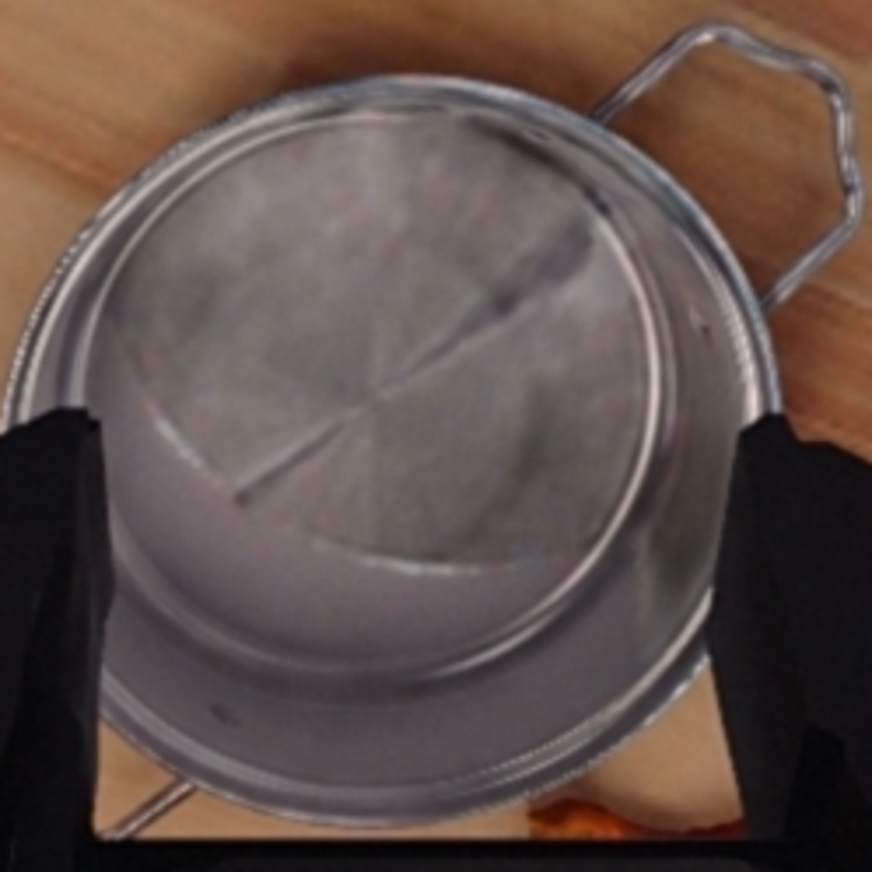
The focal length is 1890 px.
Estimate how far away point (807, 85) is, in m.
0.257
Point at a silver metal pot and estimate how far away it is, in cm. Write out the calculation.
Position in the image: (383, 572)
Endpoints: (393, 73), (515, 805)
Size in pixels = sqrt((515 - 393)^2 + (805 - 73)^2) = 742 px
Real size ≈ 9.8 cm
Depth = focal length * real size / size in pixels = 1890 * 9.8 / 742 = 25.0 cm
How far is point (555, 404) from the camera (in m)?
0.264
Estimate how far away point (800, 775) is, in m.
0.124
